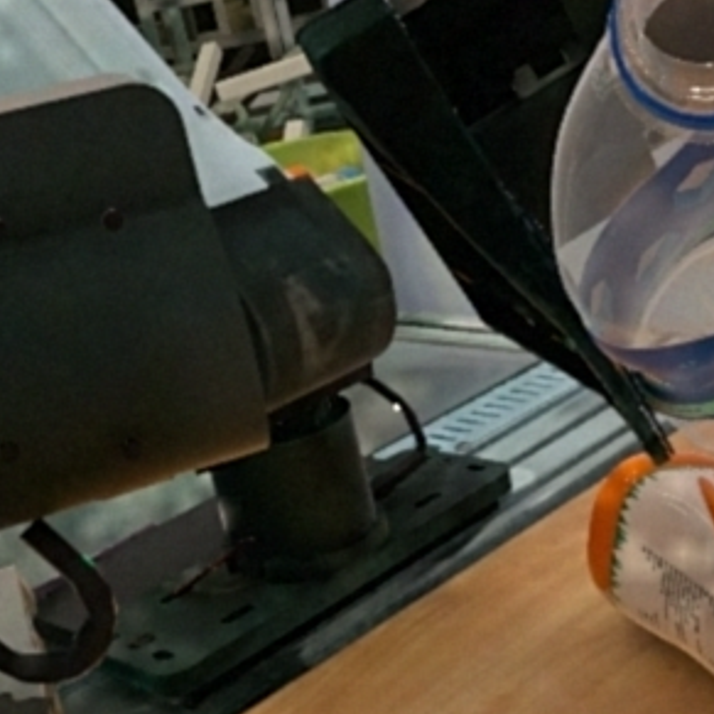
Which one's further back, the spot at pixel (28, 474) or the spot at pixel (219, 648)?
spot at pixel (219, 648)
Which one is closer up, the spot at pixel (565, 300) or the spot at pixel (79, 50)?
spot at pixel (565, 300)
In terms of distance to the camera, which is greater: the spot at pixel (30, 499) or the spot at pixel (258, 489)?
spot at pixel (258, 489)
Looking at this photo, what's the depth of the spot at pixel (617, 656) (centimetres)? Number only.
49.6
